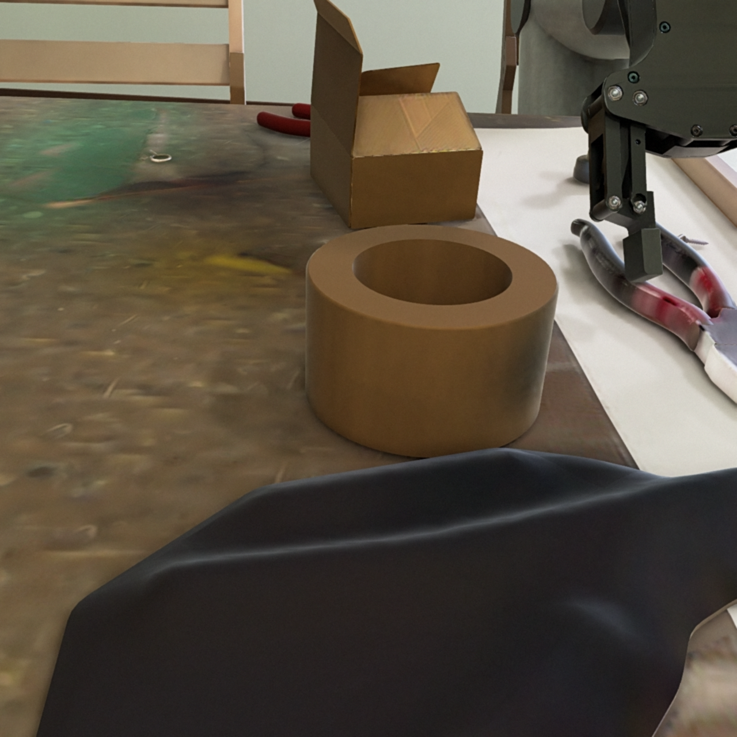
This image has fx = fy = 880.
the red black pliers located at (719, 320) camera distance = 34.7 cm
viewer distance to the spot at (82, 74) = 127.8 cm
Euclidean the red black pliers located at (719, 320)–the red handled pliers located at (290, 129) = 34.4 cm
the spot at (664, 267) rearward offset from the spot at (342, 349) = 15.1 cm
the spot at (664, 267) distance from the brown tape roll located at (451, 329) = 20.9 cm
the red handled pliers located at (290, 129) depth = 59.4 cm
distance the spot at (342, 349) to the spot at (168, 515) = 7.3 cm
